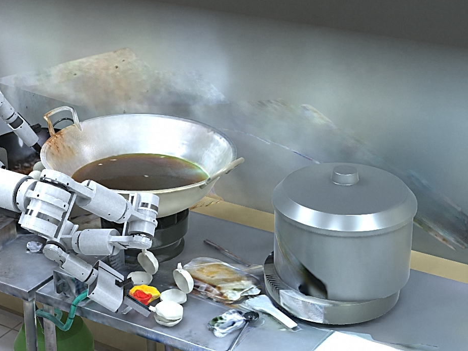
- how wide is the grey rice cooker located at [352, 219], more than 0.3 m? (yes/no)
- yes
- Give an estimate of the distance between the grey rice cooker located at [352, 219] and the white rounded container located at [188, 284]. Use m.
- approx. 0.54 m
- Need depth of the white plastic utensil located at [256, 299] from the camera. Use m.
- approx. 2.97 m
